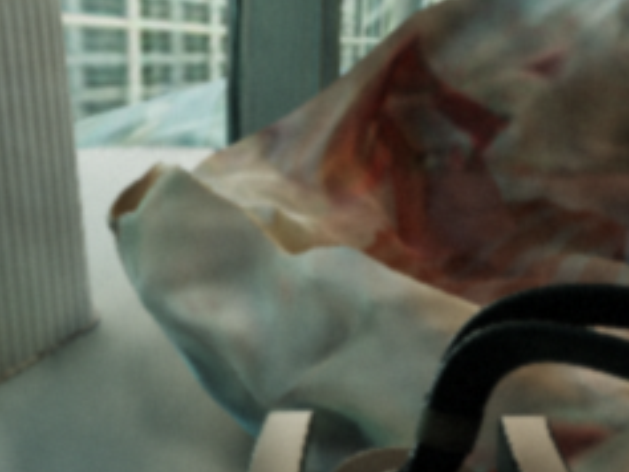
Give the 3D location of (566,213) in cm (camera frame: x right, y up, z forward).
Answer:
(14.4, 1.3, 49.7)

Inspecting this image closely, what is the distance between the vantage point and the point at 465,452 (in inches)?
4.66

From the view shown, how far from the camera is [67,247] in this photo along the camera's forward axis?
38.7cm

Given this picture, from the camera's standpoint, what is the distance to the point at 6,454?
1.041 ft

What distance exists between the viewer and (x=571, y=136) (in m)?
0.472

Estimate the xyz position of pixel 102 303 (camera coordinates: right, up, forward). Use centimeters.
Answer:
(-9.8, -3.1, 43.5)

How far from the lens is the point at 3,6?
0.339 meters

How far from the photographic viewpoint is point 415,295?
230 mm

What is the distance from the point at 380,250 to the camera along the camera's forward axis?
40.8 centimetres

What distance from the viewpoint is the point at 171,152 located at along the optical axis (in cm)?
70.6

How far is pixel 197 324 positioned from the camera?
267 mm

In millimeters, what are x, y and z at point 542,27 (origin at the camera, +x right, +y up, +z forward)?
(113, 102, 427)
